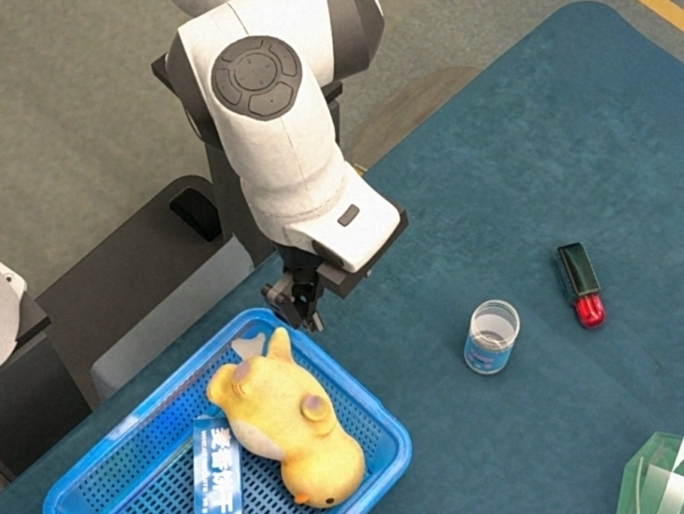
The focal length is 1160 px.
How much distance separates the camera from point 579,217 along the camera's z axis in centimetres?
151.6

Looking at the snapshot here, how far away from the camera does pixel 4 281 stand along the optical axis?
1.391 m

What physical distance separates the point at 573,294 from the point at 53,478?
0.664 meters

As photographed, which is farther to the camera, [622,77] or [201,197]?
[201,197]

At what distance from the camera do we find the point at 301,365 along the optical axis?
134.5cm

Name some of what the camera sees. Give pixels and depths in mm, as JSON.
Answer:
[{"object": "biscuit box", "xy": [208, 460], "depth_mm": 1322}, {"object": "plastic jar", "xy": [486, 323], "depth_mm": 1353}, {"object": "duck plush", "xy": [273, 400], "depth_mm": 1244}, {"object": "blue basket", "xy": [383, 469], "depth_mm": 1266}, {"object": "red-tipped container", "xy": [576, 277], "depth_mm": 1438}]

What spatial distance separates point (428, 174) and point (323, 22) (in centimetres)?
63.3

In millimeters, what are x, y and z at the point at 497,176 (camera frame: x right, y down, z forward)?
(207, -107, 1543)

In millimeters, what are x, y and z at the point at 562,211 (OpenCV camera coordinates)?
(290, -59, 1520)

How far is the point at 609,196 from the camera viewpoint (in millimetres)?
1530

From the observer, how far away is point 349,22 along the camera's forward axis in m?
0.931

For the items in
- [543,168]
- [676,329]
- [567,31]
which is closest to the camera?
[676,329]

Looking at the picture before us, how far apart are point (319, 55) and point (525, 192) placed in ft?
2.145

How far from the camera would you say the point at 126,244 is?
7.337 ft

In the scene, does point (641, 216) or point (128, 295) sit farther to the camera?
point (128, 295)

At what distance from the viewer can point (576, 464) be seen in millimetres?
1370

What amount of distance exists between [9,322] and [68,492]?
252mm

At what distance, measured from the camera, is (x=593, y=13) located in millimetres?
1662
